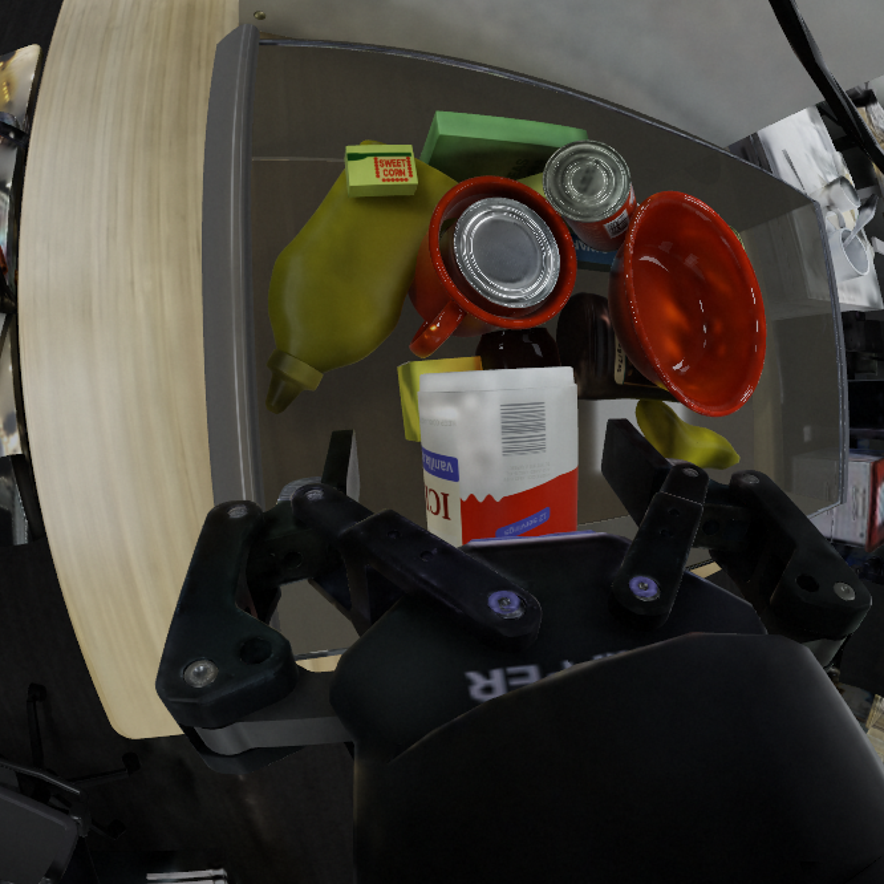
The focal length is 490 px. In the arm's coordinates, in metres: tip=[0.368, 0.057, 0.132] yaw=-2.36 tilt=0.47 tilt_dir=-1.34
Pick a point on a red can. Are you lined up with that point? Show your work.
Red can: pixel (599, 177)
Where the gripper would land: (385, 428)
Gap right in the picture ~ 0.109 m
Gap up in the picture ~ 0.144 m
Picture right, in the arm's axes = (cos(yaw), sin(yaw)) = (cos(-2.36), sin(-2.36)) = (-0.710, -0.704)
Picture up, in the arm's axes = (-sin(yaw), cos(yaw)) = (0.704, -0.710)
Move = gap right * picture right + gap up * picture up = 0.109 * (-0.710, -0.704) + 0.144 * (0.704, -0.710) = (0.024, -0.179) m
Goal = tip + move = (0.368, 0.057) + (0.024, -0.179) = (0.392, -0.122) m
Distance to move = sqrt(0.024**2 + (-0.179)**2) = 0.181 m
Lined up (within 0.02 m)? 0.181 >= 0.02, so no
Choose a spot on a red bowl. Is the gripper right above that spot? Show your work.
Red bowl: pixel (673, 240)
Where the gripper would land: (385, 428)
Gap right in the picture ~ 0.217 m
Gap up in the picture ~ 0.137 m
Picture right, in the arm's axes = (cos(yaw), sin(yaw)) = (cos(-2.36), sin(-2.36)) = (-0.710, -0.704)
Picture up, in the arm's axes = (-sin(yaw), cos(yaw)) = (0.704, -0.710)
Move = gap right * picture right + gap up * picture up = 0.217 * (-0.710, -0.704) + 0.137 * (0.704, -0.710) = (-0.058, -0.250) m
Goal = tip + move = (0.368, 0.057) + (-0.058, -0.250) = (0.310, -0.193) m
Distance to move = sqrt((-0.058)**2 + (-0.250)**2) = 0.257 m
Lined up (within 0.02 m)? 0.257 >= 0.02, so no
